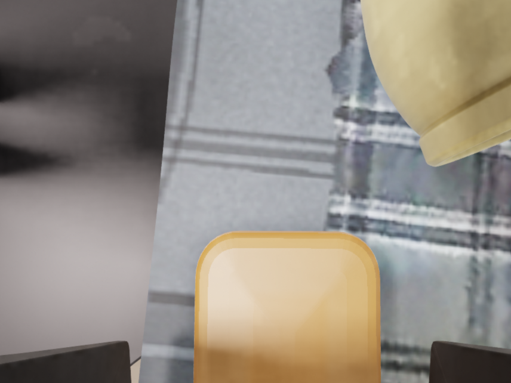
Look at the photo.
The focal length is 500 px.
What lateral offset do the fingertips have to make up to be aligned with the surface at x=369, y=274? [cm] Right 2.0 cm
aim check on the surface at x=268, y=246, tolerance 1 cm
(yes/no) No
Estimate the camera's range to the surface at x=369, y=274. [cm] 11.0 cm
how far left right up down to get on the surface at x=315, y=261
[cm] Right 0.8 cm, then up 2.3 cm
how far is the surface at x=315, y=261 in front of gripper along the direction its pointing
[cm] 0.6 cm
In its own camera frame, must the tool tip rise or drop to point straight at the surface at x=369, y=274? Up
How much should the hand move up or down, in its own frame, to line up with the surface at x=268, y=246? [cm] Up 2.6 cm
